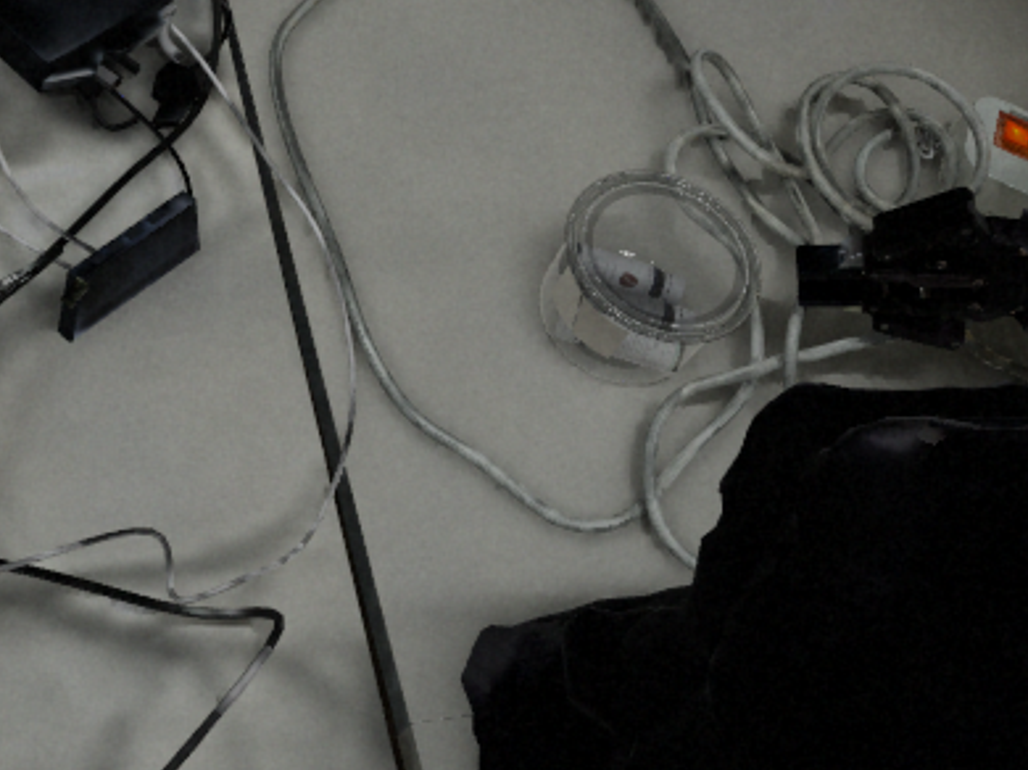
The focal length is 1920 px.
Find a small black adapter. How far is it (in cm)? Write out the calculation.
Location: (112, 267)
Edges: (60, 313), (197, 215)
Size in pixels = sqrt((197 - 60)**2 + (313 - 215)**2) = 168 px
Actual size ~ 10.6 cm
Depth = focal length * actual size / size in pixels = 1920 * 10.6 / 168 = 121.1 cm
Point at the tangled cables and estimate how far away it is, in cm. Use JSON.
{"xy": [810, 159], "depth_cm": 129.7}
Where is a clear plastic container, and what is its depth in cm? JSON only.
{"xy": [575, 307], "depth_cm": 117.4}
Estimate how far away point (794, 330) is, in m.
1.184
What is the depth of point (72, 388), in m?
1.119
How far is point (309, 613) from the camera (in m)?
1.085
